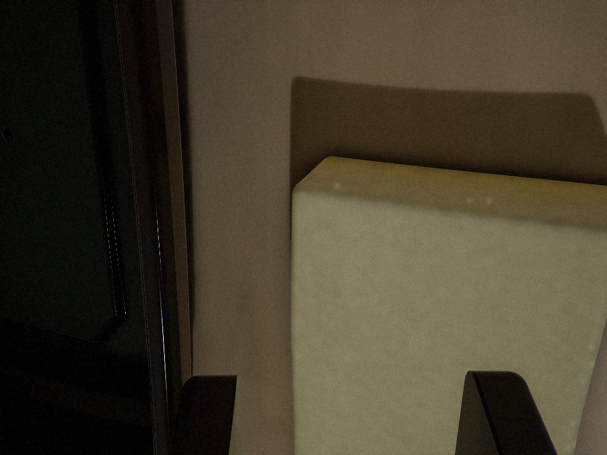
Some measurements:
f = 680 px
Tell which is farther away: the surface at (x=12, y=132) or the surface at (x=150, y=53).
surface at (x=12, y=132)
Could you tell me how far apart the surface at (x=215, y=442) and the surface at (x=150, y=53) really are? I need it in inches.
3.0
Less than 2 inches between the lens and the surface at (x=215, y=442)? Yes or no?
no
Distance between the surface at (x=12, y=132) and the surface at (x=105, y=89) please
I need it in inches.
1.4
